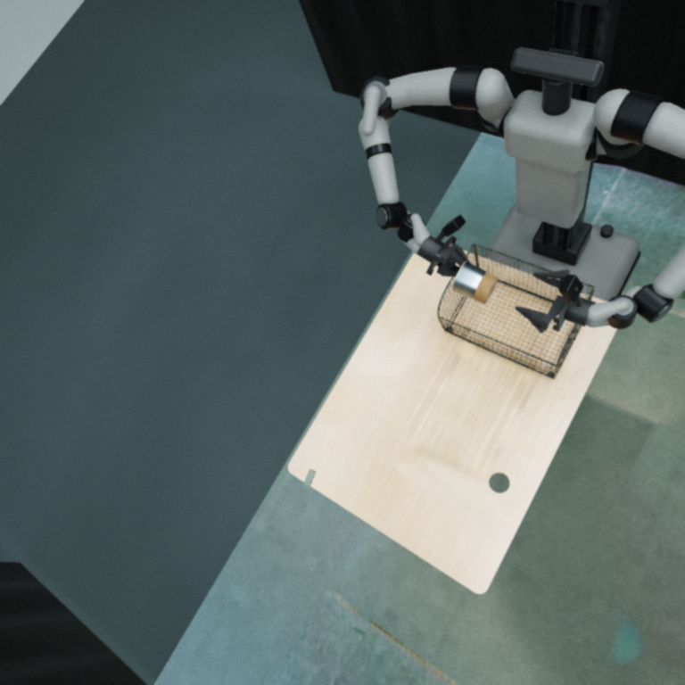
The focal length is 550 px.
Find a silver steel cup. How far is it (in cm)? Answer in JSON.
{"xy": [467, 284], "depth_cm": 126.2}
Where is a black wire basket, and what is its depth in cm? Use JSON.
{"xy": [573, 334], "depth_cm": 132.8}
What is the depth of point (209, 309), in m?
2.56
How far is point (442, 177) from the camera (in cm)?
244.6
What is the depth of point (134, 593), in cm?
216.2
